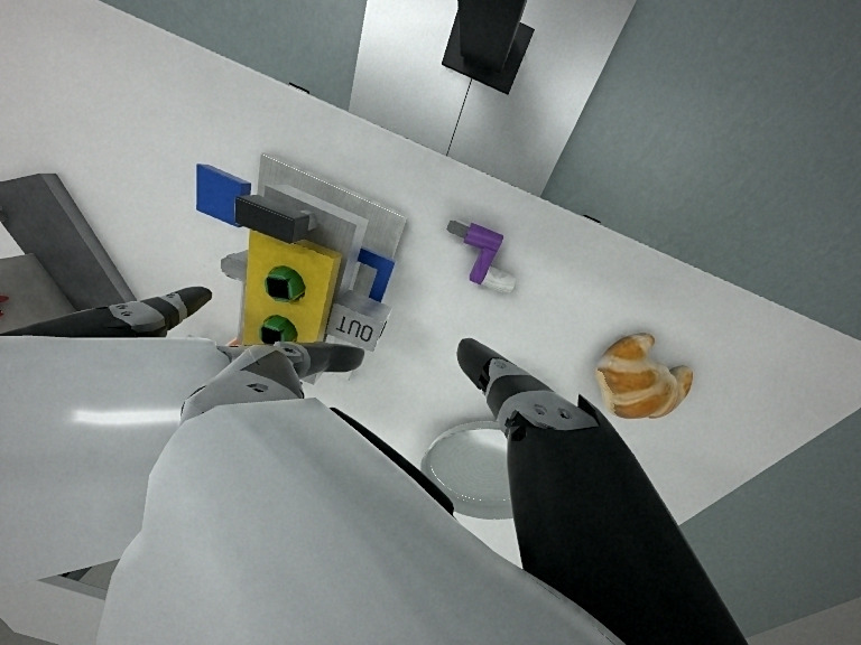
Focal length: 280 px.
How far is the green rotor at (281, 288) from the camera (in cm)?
19.2
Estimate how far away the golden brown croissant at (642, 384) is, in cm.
29.3
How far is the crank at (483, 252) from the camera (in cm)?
26.5
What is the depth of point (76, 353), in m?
0.092
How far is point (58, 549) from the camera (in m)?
0.089
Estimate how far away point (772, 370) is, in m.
0.303
